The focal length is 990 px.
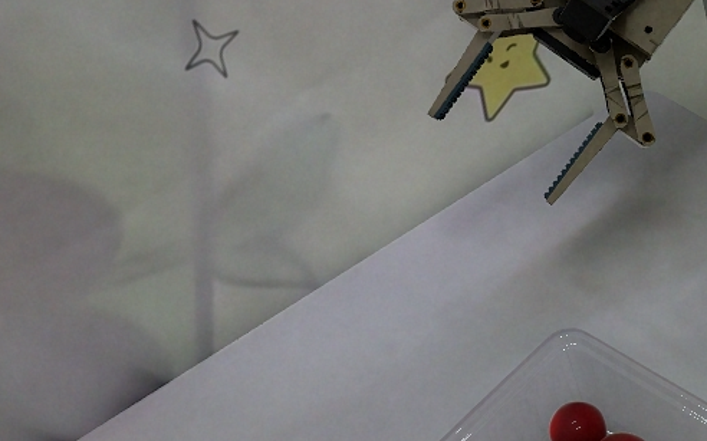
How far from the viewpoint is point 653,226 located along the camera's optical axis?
0.633 m

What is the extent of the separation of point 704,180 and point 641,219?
0.168 feet

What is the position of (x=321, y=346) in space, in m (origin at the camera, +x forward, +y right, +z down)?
(0.664, -0.021, 0.084)

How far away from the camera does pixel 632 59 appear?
21.72 inches

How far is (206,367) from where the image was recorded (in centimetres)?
69.1

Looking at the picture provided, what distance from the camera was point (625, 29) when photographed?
1.797 ft

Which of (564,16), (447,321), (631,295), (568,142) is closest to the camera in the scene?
(564,16)

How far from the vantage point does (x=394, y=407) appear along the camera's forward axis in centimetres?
60.3

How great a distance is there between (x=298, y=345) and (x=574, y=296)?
18.8 cm

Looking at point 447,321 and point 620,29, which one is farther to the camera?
point 447,321

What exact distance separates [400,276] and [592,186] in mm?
148

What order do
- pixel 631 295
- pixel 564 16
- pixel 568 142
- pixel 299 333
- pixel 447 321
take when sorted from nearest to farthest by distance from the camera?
pixel 564 16 < pixel 631 295 < pixel 447 321 < pixel 299 333 < pixel 568 142

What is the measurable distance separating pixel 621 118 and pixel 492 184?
0.177m

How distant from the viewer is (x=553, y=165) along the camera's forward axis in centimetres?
71.3

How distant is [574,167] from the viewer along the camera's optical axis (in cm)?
56.6

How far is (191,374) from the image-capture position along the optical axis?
691 millimetres

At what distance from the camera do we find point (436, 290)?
66.3 cm

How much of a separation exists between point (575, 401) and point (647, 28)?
0.690 feet

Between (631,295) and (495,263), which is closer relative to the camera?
(631,295)

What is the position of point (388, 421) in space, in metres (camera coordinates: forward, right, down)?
(0.597, 0.021, 0.121)

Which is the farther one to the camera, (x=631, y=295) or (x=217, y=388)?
(x=217, y=388)

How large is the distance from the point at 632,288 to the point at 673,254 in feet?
0.114

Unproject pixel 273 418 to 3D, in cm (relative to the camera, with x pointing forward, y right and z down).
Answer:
(63.3, -5.0, 12.6)
